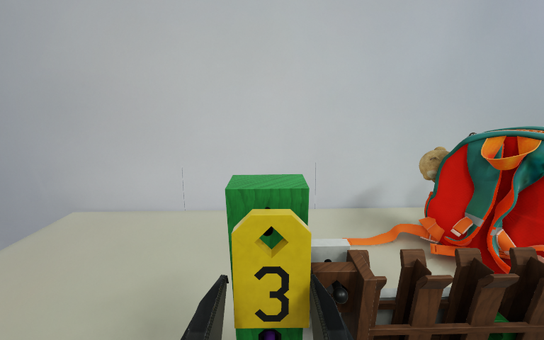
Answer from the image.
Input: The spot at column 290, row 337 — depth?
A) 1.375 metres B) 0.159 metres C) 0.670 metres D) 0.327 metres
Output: B
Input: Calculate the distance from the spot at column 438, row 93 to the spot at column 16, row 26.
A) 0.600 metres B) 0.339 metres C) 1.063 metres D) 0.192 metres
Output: C
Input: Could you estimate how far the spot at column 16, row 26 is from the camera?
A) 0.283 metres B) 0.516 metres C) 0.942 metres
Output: B
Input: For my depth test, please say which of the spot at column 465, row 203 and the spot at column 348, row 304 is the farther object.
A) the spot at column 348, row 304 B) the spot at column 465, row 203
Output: B
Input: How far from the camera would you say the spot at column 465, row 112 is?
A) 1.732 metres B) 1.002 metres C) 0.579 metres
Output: C
